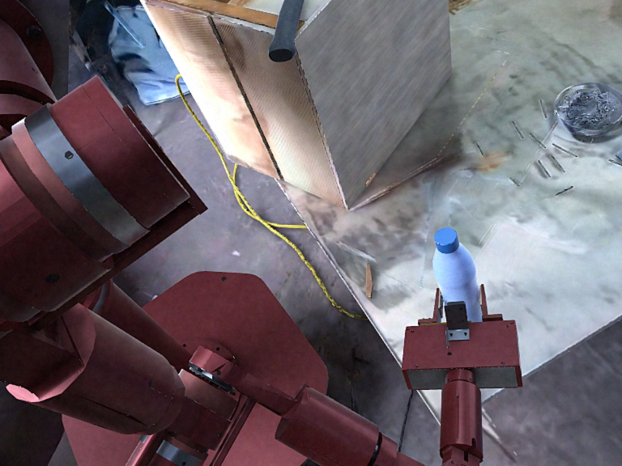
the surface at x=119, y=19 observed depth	2.24 metres
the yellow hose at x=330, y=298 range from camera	1.58 metres
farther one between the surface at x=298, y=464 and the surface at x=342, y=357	the surface at x=342, y=357
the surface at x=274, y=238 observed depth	1.75 metres
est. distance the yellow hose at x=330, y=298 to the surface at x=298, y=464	0.54 metres
